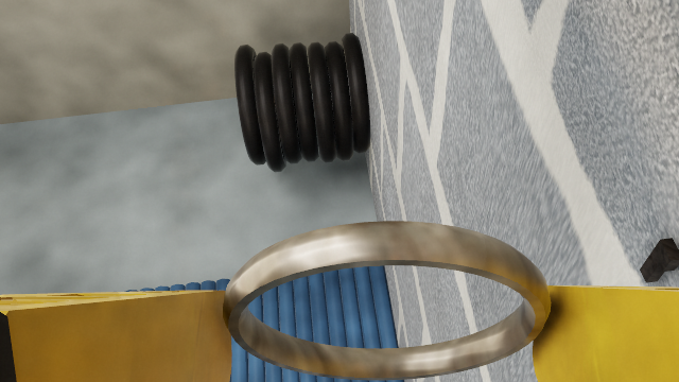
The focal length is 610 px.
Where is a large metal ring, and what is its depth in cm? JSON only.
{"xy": [381, 362], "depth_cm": 11.3}
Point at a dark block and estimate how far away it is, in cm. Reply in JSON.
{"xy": [664, 249], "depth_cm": 44.0}
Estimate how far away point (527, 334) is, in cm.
9.5
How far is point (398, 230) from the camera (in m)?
0.07
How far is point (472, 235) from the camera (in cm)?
7.8
